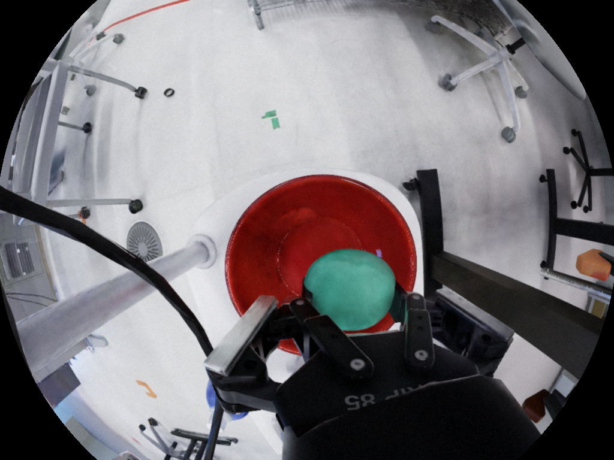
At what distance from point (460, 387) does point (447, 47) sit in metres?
1.181

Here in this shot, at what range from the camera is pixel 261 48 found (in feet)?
1.959

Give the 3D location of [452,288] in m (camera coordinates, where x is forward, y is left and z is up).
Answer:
(0.475, -0.394, -0.159)

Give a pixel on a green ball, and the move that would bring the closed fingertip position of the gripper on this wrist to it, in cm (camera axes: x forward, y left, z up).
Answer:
(338, 278), offset (-4.1, 1.3, 1.5)

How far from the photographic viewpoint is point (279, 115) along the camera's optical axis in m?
0.632

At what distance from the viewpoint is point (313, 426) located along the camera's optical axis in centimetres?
4.4

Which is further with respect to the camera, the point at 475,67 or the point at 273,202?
the point at 475,67

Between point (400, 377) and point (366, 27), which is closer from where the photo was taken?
point (400, 377)

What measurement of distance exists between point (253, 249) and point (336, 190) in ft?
0.292

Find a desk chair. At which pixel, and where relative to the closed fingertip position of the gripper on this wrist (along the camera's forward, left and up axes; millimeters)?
[450,81], offset (369, -498, 595)

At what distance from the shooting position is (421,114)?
620 mm

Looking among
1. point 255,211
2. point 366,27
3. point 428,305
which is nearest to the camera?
point 428,305

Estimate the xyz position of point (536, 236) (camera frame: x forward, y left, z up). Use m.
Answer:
(0.660, -1.200, -0.036)

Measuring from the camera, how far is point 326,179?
0.153m

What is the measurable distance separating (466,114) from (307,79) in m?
0.648

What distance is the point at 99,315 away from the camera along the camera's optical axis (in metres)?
0.074

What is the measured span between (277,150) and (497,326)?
67.8cm

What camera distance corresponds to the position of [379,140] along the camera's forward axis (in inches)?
25.04

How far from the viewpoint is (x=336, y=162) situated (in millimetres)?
648
